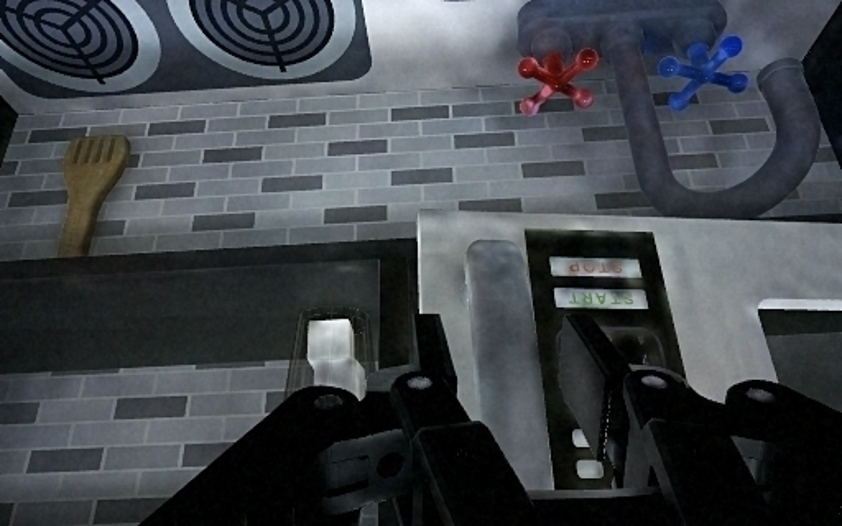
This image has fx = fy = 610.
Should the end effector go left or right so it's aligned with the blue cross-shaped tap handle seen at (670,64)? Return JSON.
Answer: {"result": "right"}
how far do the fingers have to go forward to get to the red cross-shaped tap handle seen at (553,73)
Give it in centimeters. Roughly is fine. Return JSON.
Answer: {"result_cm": 24}
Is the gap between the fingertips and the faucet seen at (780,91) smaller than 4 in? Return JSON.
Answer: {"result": false}
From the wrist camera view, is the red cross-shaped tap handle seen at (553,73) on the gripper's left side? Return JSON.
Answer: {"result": false}
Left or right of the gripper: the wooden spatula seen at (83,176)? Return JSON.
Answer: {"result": "left"}
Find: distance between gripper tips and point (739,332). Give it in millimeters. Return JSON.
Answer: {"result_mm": 96}
